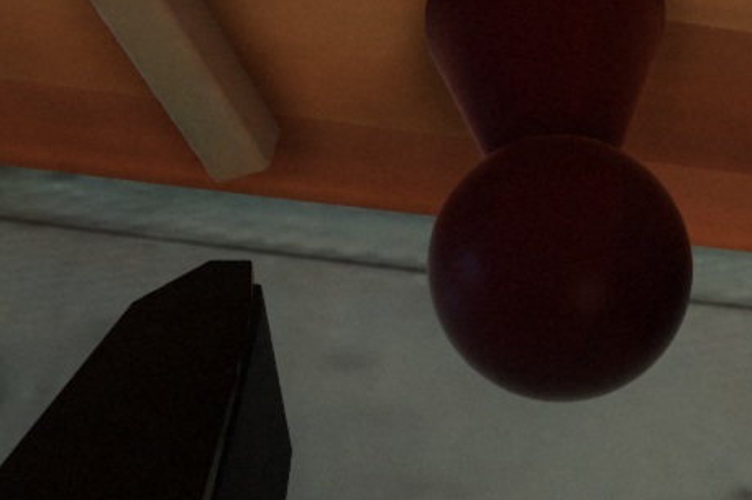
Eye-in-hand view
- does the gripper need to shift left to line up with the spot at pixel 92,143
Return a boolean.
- true
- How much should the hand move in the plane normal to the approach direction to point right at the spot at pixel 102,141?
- To center the spot at pixel 102,141 on the tool axis, the gripper moves 7.8 centimeters to the left and 2.2 centimeters down.
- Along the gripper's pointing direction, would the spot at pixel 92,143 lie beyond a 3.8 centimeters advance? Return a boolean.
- true
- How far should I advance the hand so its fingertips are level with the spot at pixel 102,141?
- The approach depth from the fingertips to the spot at pixel 102,141 is about 7.9 centimeters.
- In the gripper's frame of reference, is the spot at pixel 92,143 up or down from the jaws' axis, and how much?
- For the arm to point straight at the spot at pixel 92,143, its up/down shift in gripper coordinates is 2.3 centimeters down.
